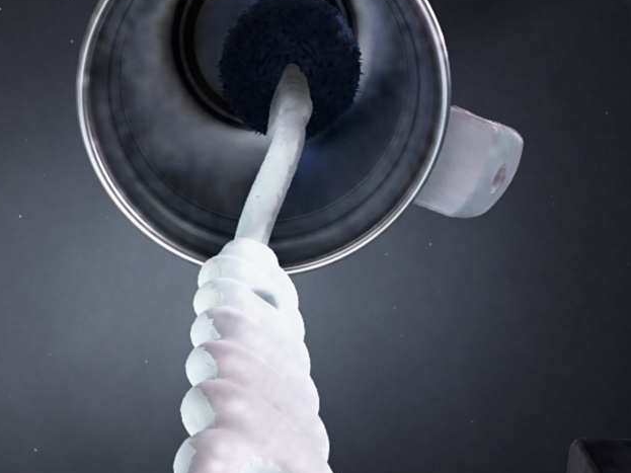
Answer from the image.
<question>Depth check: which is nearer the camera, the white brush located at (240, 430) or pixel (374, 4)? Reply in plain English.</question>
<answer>Looking at the white brush located at (240, 430) and pixel (374, 4), what sits nearer the lens is the white brush located at (240, 430).</answer>
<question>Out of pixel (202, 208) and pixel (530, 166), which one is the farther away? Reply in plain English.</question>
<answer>Of pixel (202, 208) and pixel (530, 166), the one farther from the camera is pixel (530, 166).</answer>
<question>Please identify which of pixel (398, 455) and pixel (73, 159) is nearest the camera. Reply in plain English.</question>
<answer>Of pixel (398, 455) and pixel (73, 159), the shallower in depth is pixel (73, 159).</answer>
